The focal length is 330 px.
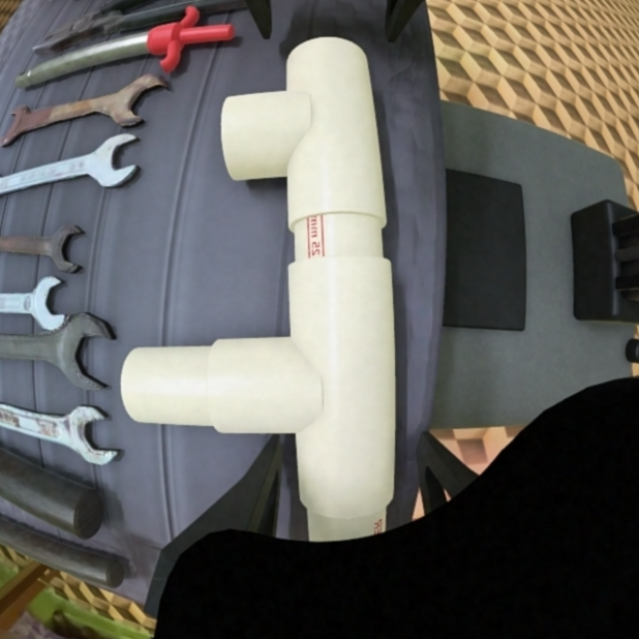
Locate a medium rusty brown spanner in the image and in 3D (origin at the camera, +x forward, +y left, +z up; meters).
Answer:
[123,108], at (0.134, 0.107, 0.115)

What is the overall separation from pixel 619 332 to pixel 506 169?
31.7 centimetres

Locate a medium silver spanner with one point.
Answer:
(23,180)

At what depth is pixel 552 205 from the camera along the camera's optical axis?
14.73 inches

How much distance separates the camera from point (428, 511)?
0.113 meters

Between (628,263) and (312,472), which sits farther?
(628,263)

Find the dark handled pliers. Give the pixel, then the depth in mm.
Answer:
(71, 35), 128 mm

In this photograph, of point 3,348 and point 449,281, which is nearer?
point 3,348

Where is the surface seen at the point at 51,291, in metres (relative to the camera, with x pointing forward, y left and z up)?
(0.137, 0.143, 0.015)

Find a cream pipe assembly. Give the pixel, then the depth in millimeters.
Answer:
(344, 403), 103 millimeters

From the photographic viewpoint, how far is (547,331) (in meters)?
0.375

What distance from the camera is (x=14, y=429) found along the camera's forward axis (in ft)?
0.442

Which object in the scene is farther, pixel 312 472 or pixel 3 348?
pixel 3 348

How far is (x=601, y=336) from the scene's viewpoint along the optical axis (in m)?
0.376

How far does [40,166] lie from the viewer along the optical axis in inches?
5.27

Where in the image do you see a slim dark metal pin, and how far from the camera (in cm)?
(36,550), 12.1 cm

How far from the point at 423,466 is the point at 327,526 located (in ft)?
0.151

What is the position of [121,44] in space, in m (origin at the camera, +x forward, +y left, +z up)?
(0.125, 0.118, 0.164)

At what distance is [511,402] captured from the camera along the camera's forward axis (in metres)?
0.375

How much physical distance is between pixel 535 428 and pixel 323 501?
0.360ft

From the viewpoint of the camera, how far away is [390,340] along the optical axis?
0.365ft

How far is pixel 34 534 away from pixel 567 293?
619 mm

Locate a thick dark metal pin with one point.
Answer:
(51, 500)
